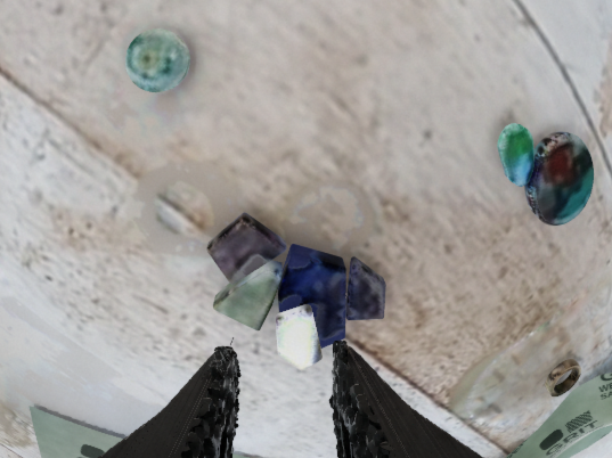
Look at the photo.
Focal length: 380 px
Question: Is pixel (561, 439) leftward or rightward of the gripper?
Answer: right

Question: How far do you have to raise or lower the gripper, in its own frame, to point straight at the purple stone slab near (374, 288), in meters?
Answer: up 0.013

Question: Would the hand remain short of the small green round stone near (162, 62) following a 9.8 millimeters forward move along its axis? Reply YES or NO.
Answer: YES

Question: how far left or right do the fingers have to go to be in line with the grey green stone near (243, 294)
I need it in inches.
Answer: left 0.5

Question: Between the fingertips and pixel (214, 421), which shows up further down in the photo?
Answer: pixel (214, 421)

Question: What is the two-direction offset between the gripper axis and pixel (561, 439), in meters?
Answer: right 0.171, down 0.099

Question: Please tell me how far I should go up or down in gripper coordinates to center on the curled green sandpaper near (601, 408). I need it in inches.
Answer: down 2.7

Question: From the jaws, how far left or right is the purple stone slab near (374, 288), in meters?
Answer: right 0.026

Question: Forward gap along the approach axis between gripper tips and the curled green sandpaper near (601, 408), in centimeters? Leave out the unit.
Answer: 1.0

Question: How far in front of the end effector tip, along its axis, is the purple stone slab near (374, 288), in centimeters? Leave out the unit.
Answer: 1.7

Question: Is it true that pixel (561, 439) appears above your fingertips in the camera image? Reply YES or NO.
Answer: NO

